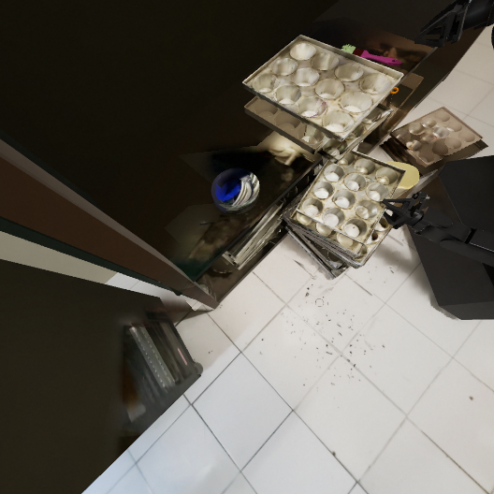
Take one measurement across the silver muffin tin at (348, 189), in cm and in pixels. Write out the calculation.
True size ≈ 27.0 cm
Opposite edges: (318, 173), (385, 209)
Apparent size = √((385 − 318)² + (209 − 173)²) = 76 px
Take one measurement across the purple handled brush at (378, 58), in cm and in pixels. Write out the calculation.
True size ≈ 21.0 cm
Opposite edges: (342, 47), (400, 65)
Apparent size = √((400 − 342)² + (65 − 47)²) = 61 px
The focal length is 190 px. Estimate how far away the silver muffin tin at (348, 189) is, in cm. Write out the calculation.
Distance from the camera = focal length × true size / apparent size = 190 × 27.0 / 76 = 67.5 cm
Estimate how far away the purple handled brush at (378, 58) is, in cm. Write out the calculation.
Distance from the camera = focal length × true size / apparent size = 190 × 21.0 / 61 = 65.4 cm
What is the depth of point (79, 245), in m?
0.194
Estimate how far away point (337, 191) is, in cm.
70.2
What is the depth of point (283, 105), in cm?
51.4
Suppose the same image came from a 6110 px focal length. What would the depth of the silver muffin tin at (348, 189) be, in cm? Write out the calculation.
Distance from the camera = focal length × true size / apparent size = 6110 × 27.0 / 76 = 2170.7 cm
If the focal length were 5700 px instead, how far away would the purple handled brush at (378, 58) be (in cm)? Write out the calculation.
Distance from the camera = focal length × true size / apparent size = 5700 × 21.0 / 61 = 1962.3 cm
